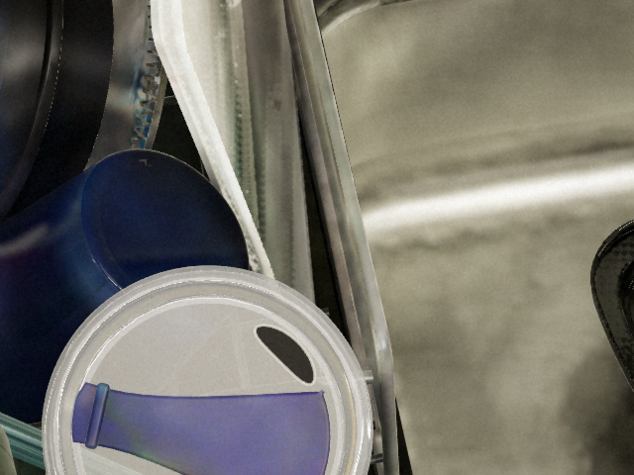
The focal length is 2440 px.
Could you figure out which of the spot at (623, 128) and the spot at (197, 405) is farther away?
I'd go with the spot at (623, 128).
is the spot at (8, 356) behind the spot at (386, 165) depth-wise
no
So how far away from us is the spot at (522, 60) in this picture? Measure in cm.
That's 103.2 cm.
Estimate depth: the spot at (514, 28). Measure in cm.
Somewhere near 101.5 cm.
